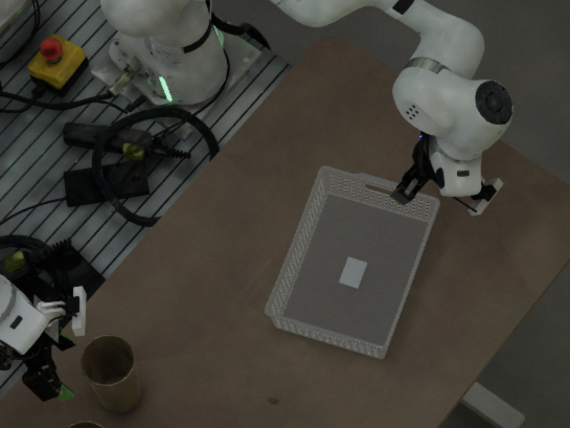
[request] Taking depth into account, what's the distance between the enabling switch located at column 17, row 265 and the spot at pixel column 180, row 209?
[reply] Around 0.31 m.
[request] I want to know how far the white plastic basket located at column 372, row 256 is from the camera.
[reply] Around 3.39 m.
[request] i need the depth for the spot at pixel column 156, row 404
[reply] Around 3.30 m.
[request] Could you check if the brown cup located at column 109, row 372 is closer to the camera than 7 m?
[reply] Yes.
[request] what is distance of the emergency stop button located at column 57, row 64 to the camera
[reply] Around 3.68 m.
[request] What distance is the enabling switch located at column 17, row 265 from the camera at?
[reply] Around 3.51 m.
